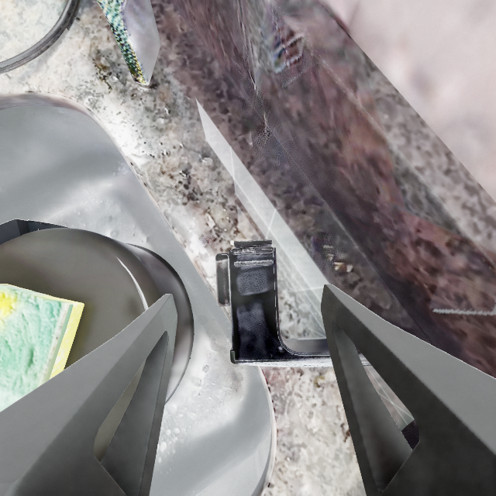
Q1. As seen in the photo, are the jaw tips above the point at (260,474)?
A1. yes

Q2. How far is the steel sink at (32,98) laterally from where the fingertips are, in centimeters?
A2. left: 17.8 centimeters

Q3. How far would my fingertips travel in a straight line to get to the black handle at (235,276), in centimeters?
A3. approximately 4.1 centimeters

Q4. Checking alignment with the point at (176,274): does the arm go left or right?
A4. left

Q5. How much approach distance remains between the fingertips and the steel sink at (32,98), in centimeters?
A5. approximately 18.3 centimeters

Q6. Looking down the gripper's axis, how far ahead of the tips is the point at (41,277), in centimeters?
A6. approximately 11.0 centimeters

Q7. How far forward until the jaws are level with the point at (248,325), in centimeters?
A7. approximately 1.9 centimeters

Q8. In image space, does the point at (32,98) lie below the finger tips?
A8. no

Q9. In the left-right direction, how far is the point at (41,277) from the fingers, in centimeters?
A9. left: 18.2 centimeters

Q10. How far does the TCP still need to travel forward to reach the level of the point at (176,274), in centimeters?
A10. approximately 18.8 centimeters

